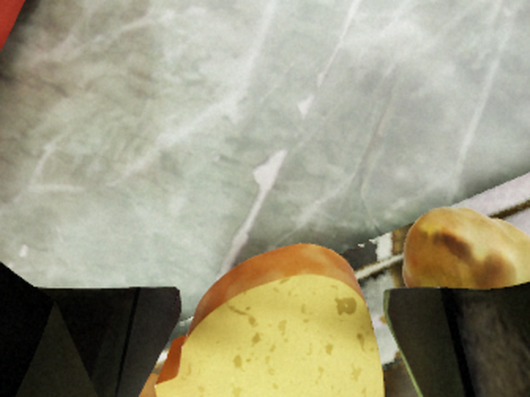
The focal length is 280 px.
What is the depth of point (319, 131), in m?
0.13
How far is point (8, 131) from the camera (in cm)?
14.2
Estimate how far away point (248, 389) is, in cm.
11.1
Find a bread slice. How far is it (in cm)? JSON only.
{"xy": [264, 326], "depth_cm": 10.6}
